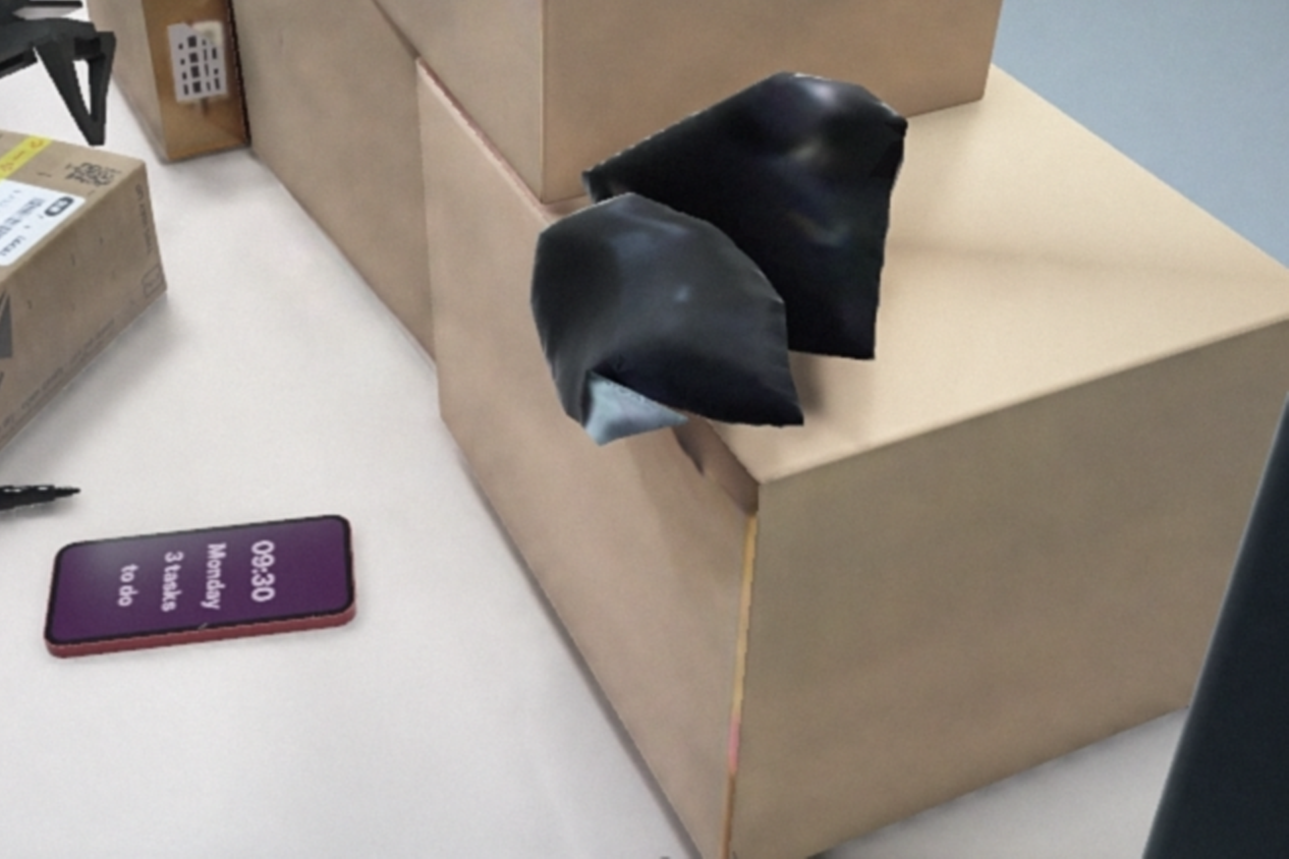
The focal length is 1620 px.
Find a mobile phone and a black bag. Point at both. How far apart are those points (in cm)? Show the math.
Mobile phone: at (268, 559), depth ≈ 85.4 cm
Black bag: at (729, 219), depth ≈ 61.5 cm
Offset in the image plane ≈ 27.2 cm
Depth offset = 85.4 - 61.5 = 23.9 cm
Distance = √(offset in the image plane² + depth offset²) = √(27.2² + 23.9²) = 36.2 cm
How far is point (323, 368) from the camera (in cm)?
100.1
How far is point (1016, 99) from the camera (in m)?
0.776
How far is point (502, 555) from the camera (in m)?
0.865
